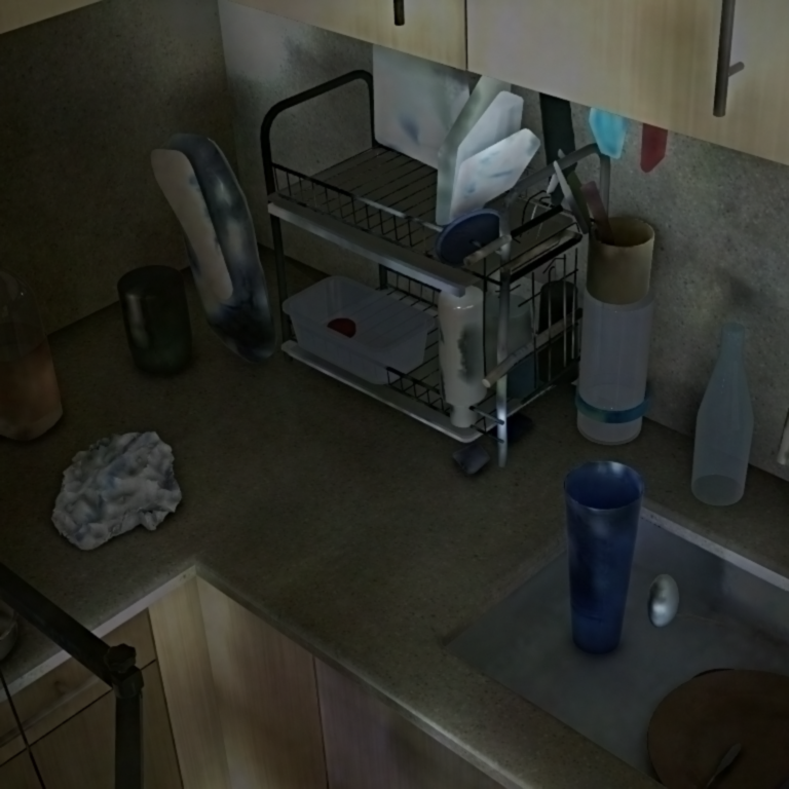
Estimate the bottle at (728, 449)'s real width, not how big it looks in the image. Use a full sentence. -> The breadth of the bottle at (728, 449) is about 7 cm.
What would you say the width of the blue cup at (606, 576) is? Use a full sentence. -> Side to side, the width of the blue cup at (606, 576) is about 8 cm.
How much distance lies between the dish rack at (399, 233) and the clear container at (389, 327), point to point? Use a full sentence. -> The distance separating the dish rack at (399, 233) and the clear container at (389, 327) is roughly 23 cm.
Which sits closer to the camera, the cutlery cup at (605, 266) or the clear container at (389, 327), in this frame? Use a full sentence. -> Looking at the cutlery cup at (605, 266) and the clear container at (389, 327), the camera sits closer to the cutlery cup.
